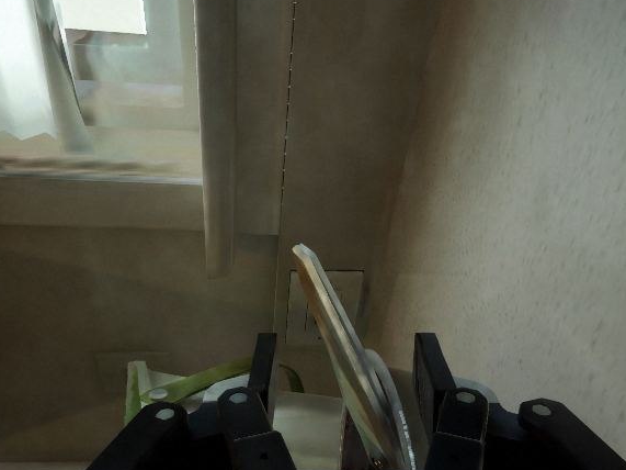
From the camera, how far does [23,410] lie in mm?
774

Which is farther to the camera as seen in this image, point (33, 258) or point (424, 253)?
point (33, 258)

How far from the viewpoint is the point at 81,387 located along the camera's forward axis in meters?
0.749

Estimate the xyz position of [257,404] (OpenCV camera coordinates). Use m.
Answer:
(-0.015, 0.045, 0.160)

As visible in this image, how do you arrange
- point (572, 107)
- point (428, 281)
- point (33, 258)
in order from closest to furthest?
point (572, 107) → point (428, 281) → point (33, 258)

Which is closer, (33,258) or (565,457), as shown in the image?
(565,457)

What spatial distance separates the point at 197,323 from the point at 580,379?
0.508m

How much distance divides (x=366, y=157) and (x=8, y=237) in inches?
14.05

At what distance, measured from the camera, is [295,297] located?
62.7cm

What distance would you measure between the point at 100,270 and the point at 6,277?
0.097m

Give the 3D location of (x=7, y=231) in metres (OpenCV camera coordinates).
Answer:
(-0.295, -0.004, 0.579)

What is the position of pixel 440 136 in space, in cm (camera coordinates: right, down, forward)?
(9.1, -7.0, 42.6)

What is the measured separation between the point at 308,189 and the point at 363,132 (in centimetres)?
7.5

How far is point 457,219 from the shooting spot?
0.383m

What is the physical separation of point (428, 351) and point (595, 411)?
0.268ft

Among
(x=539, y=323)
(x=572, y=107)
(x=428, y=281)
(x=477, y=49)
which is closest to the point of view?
(x=572, y=107)

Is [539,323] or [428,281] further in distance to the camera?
[428,281]

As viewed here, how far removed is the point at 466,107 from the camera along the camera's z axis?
1.223ft

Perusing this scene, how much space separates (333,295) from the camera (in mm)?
207

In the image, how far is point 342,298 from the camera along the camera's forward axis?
0.632 m

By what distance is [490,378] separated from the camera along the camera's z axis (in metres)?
0.323

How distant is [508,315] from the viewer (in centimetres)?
30.3

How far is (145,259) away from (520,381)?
427mm
